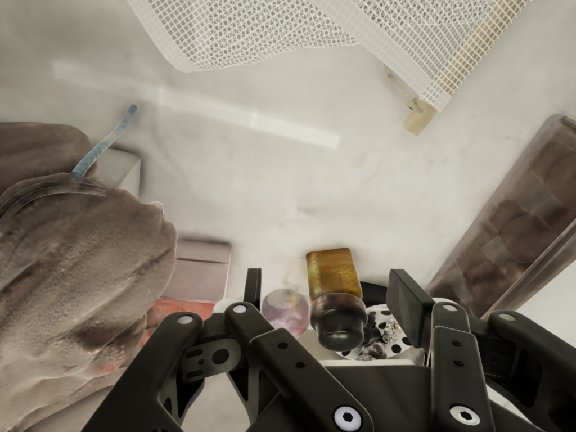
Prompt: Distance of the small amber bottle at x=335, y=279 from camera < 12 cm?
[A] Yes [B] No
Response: B

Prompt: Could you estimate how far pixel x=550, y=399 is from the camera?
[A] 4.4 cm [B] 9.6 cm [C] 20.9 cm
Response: B

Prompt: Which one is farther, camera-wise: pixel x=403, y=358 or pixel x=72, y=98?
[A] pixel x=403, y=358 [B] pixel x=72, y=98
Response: A

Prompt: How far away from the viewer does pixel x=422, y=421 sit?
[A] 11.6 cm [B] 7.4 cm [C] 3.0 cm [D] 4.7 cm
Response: B

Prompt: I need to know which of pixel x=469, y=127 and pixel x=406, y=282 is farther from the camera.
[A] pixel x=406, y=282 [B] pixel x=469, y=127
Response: B

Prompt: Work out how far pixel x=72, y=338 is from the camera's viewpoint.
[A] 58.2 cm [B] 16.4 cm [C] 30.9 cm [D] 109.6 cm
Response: B

